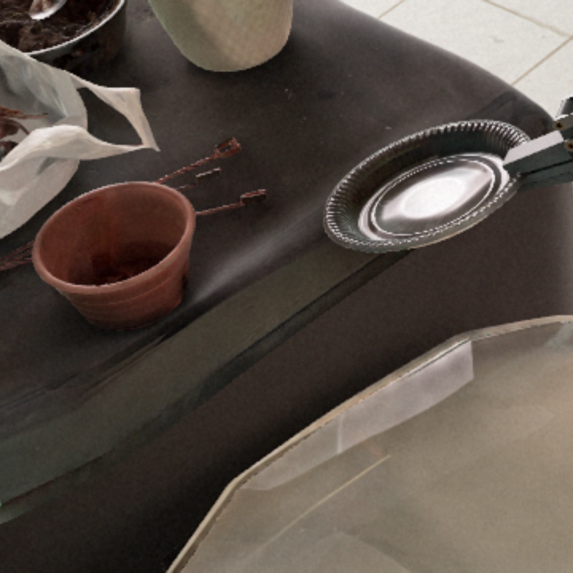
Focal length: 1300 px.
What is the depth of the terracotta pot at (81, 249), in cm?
105.7
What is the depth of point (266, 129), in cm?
122.2
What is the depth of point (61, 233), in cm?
106.7
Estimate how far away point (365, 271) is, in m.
1.083
